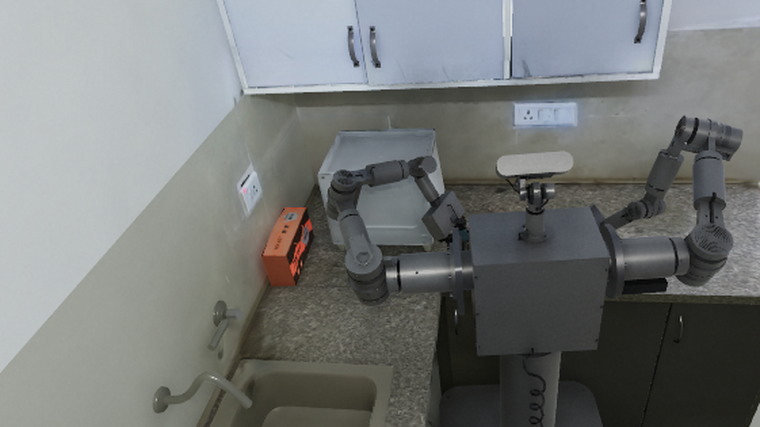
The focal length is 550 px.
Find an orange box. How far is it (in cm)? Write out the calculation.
Pixel: (290, 221)
Opposite edges: (273, 285), (302, 207)
Apparent span = sqrt((302 - 273)^2 + (285 - 207)^2) = 83 px
True span ≈ 29.7 cm
Depth = focal length * true span / apparent span = 550 * 29.7 / 83 = 196.8 cm
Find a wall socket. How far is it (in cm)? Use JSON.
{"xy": [249, 191], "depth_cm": 170.2}
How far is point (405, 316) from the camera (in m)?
1.686
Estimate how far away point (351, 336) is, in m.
1.640
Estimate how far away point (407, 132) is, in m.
1.966
